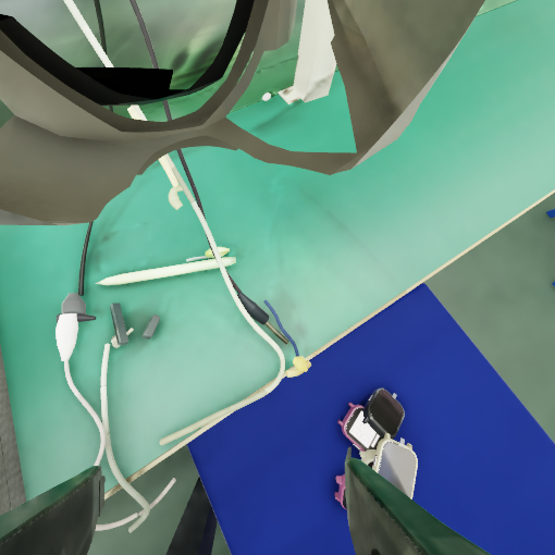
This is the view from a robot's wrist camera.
> closer to the fingers: the pale green stick seen at <199, 267> or the watch seen at <379, 407>
Reply in plain English.
Considering the pale green stick seen at <199, 267> and the watch seen at <379, 407>, the one nearest the gripper tips turns out to be the pale green stick.
> Distance from the jaw tips to the white cable seen at <196, 207> along the approach axis? I need it in centimeters. Reply in plain English.
Only counting the approach direction, the white cable seen at <196, 207> is forward of the fingertip plane by 18.3 centimetres.
> how much to nudge the hand left or right for the white cable seen at <196, 207>
I need it in centimeters. Reply in plain English.
Laterally, the white cable seen at <196, 207> lies away from the gripper tips by 4.9 centimetres left.
> Q: Based on the wrist camera image, which vertical direction must the end effector shift to point directly at the white cable seen at <196, 207>? Reply in plain English.
Per the wrist feed, pointing the jaws at the white cable seen at <196, 207> needs a move up.
> how much distance between gripper fingers and pixel <466, 370>
I need it in centimeters. Reply in plain English.
Pixel <466, 370> is located 43.1 centimetres from the end effector's fingertips.
